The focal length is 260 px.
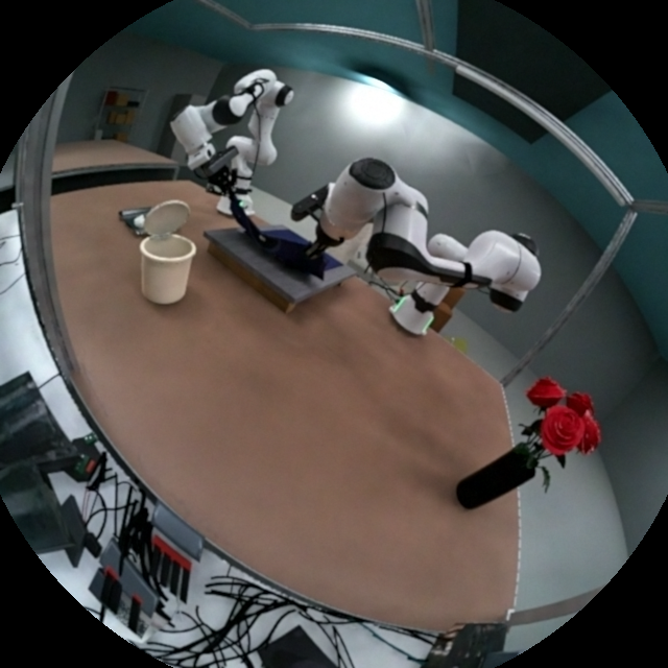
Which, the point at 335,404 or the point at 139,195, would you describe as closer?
the point at 335,404

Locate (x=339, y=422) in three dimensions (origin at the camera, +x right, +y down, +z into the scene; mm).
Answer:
(13, 193, 537)

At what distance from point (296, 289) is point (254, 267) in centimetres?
14.5

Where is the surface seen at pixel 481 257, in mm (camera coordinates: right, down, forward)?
(276, -143, 408)

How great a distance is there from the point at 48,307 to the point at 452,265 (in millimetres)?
665

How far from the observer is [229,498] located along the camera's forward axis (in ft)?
1.04

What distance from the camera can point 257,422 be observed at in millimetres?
448

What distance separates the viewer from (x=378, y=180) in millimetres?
321

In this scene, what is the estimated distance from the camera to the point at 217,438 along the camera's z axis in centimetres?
38.4

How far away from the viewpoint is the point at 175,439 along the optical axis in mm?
342

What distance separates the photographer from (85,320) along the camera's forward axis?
14.84 inches

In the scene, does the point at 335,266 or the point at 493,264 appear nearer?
the point at 493,264

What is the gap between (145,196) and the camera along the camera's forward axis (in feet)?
3.06

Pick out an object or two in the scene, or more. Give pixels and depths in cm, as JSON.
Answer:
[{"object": "cream bin", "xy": [162, 267], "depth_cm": 46.7}, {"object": "board", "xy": [279, 280], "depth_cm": 71.6}, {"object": "black vase", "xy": [476, 485], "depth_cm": 45.1}]

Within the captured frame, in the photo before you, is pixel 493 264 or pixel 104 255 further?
pixel 104 255

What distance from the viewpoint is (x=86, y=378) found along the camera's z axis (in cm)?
30.9

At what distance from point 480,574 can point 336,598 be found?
0.37 meters

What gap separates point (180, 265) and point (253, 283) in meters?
0.28
